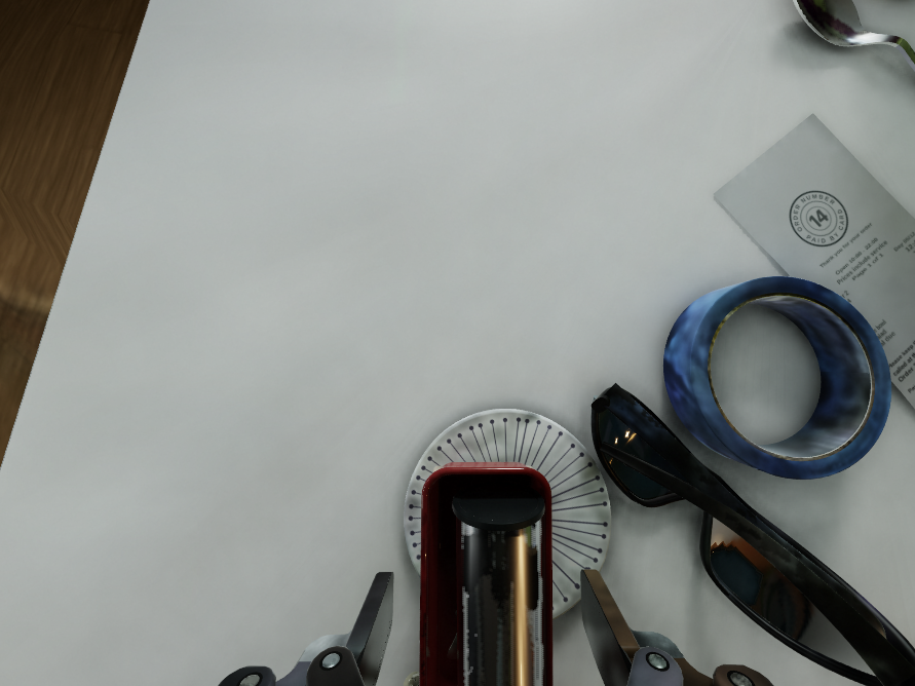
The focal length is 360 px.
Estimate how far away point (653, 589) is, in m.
0.18
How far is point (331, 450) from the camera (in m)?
0.19
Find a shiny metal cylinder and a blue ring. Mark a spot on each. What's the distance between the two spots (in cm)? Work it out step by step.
Shiny metal cylinder: pixel (500, 581), depth ≈ 12.2 cm
Blue ring: pixel (823, 446), depth ≈ 17.2 cm
Gap in the image plane ≈ 16.0 cm
Depth gap = 17.2 − 12.2 = 5.0 cm
Distance = √(gap in the image plane² + depth gap²) = √(16.0² + 5.0²) = 16.8 cm
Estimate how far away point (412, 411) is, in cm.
19.3
